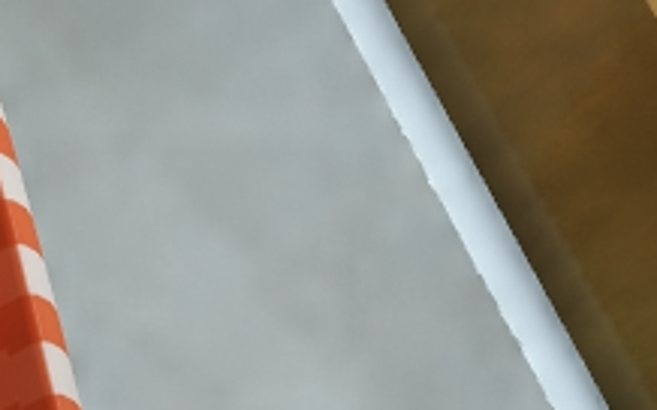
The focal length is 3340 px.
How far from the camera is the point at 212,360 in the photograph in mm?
382

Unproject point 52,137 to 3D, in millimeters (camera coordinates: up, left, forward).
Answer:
(8, 33, 400)

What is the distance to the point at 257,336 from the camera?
37.9 cm

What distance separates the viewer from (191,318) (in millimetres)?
385

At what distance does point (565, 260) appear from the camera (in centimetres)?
37.1

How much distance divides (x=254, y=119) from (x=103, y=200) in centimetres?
2.3

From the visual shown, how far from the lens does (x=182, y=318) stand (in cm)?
38.5

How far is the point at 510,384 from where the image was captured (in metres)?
0.359

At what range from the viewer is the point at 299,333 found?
0.375 m

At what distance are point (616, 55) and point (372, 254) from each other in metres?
0.035

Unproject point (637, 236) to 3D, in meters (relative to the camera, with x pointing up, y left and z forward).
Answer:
(-0.003, -0.034, 0.366)

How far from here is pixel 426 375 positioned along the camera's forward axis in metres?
0.365

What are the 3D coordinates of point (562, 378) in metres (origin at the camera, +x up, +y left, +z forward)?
(-0.019, -0.025, 0.361)

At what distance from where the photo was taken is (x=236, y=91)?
15.15 inches
